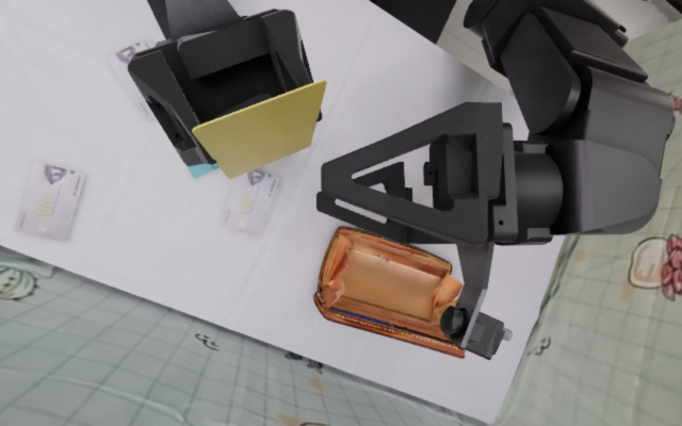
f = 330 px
which is deeper the yellow card at (226, 140) or the brown zip wallet at (411, 285)
(A) the brown zip wallet (B) the yellow card
(A) the brown zip wallet

which is deeper point (135, 233) or point (171, 94)
(A) point (171, 94) (B) point (135, 233)
(B) point (135, 233)

How far from the silver card at (247, 201) is the brown zip wallet at (411, 285)?
(A) 16.8 inches (B) 10.4 inches
(B) 10.4 inches

How far does the camera sit from the silver card at (247, 201)?
(A) 10.4 inches (B) 30.2 inches (C) 17.7 inches
(C) 17.7 inches

Report the depth value at point (144, 252).
(A) 6.7 inches (B) 10.6 inches (C) 4.2 inches (D) 16.8 inches
(D) 16.8 inches

Quick sanity check: point (122, 115) more than 10 inches out from the camera?
(A) Yes (B) No
(A) Yes

So how far away from us is point (356, 257) in this picture?
(A) 18.6 inches (B) 28.2 inches
(A) 18.6 inches

